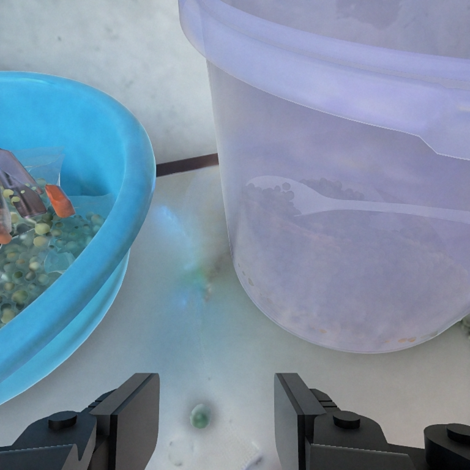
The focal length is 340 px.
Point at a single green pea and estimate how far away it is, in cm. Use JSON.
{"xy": [196, 420], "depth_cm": 17.8}
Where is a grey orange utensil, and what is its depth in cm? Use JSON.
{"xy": [15, 169], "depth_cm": 22.4}
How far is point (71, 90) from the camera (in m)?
0.228
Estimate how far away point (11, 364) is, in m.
0.116
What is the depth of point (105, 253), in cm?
13.9
